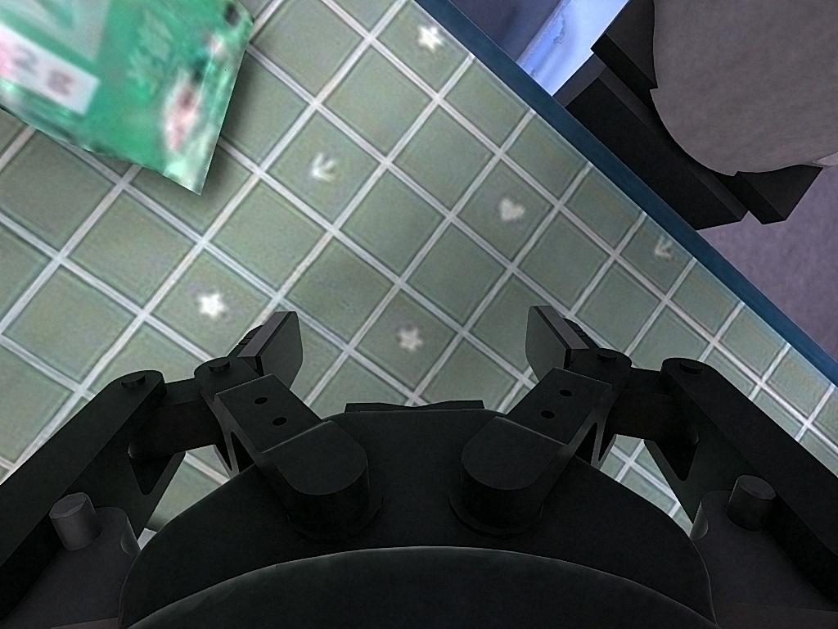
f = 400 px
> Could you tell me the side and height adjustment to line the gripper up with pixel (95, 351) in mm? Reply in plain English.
In its own frame, the gripper should go toward pixel (95, 351) by 168mm to the left and 35mm down.
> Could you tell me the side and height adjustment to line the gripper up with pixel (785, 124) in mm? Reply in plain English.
In its own frame, the gripper should go toward pixel (785, 124) by 202mm to the right and 76mm up.
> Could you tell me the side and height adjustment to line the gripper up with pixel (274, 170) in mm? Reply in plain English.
In its own frame, the gripper should go toward pixel (274, 170) by 77mm to the left and 53mm up.
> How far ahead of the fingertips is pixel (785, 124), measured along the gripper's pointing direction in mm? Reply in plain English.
Depth-wise, along the approach, pixel (785, 124) lies in front of the fingers by 93mm.
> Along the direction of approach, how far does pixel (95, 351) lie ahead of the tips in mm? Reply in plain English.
Measured along the approach axis, the fingertips are short of pixel (95, 351) by 48mm.
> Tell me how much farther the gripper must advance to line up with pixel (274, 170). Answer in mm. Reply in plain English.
In the pointing direction, the distance still to close between the jaws and pixel (274, 170) is 95mm.
